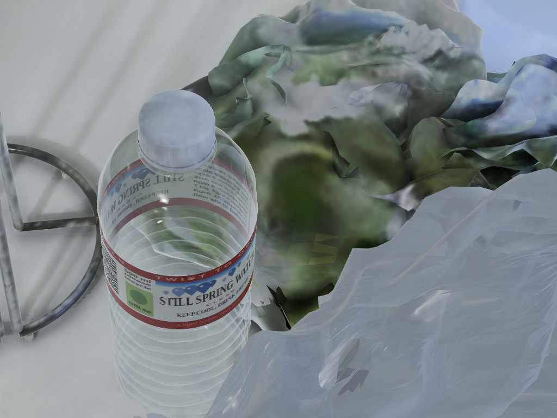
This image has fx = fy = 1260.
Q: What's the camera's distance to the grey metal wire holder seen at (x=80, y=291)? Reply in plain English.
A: About 63 cm.
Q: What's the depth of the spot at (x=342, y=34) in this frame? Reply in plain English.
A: 63 cm or so.
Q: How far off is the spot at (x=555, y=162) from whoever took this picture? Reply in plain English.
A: The depth is 61 cm.
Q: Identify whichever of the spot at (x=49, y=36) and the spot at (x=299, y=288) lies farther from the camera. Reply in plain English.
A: The spot at (x=49, y=36) is more distant.
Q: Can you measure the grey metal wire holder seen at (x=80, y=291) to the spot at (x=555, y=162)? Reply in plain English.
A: I'd say 24 cm.
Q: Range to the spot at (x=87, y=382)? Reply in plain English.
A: Somewhere near 61 cm.
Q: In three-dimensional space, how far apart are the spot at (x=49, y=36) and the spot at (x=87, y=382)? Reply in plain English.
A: 23 cm
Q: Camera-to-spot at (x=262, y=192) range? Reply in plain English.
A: Close to 58 cm.
